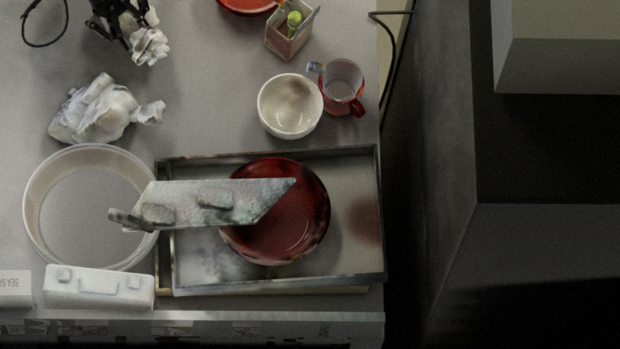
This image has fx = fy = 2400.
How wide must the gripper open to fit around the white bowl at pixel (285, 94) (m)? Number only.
0.13
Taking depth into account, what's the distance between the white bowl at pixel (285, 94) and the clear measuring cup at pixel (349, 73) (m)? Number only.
0.13
